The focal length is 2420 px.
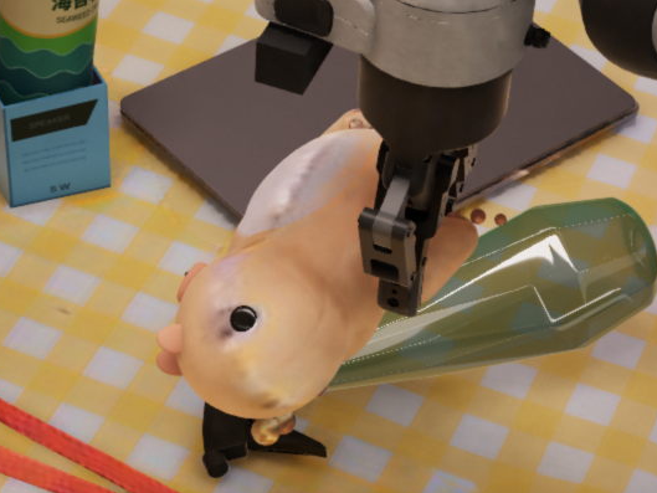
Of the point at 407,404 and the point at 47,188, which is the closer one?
the point at 407,404

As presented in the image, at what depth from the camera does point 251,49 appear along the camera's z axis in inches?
67.07

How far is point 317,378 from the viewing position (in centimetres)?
127.3

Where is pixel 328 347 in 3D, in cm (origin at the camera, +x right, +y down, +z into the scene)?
(0.0, 5.3, 127.0)

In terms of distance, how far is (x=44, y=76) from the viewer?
1538mm

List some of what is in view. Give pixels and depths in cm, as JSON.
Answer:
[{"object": "blue box", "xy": [44, 135], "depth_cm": 156.2}, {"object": "red lanyard", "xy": [86, 455], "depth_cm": 143.3}]

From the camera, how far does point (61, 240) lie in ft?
5.151

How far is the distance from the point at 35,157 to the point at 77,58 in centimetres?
7.4

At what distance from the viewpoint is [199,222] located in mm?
1593

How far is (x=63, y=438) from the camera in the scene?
144.0 cm

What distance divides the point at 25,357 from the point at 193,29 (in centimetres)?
34.9

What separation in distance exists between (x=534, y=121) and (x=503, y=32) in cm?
54.5

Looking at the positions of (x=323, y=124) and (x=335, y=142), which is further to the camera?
(x=323, y=124)

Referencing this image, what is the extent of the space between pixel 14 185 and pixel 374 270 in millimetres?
422

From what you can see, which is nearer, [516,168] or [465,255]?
[465,255]

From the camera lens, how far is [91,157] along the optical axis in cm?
158.9

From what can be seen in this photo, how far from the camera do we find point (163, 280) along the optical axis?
5.089ft

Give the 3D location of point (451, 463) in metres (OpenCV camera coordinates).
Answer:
(0.074, 0.131, 1.456)
